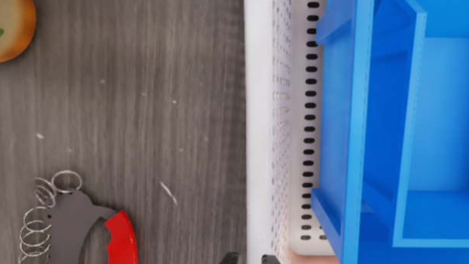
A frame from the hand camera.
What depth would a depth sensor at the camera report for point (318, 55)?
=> 25.5 cm
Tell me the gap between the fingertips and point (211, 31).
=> 18.7 cm
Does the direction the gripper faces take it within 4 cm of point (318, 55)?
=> no
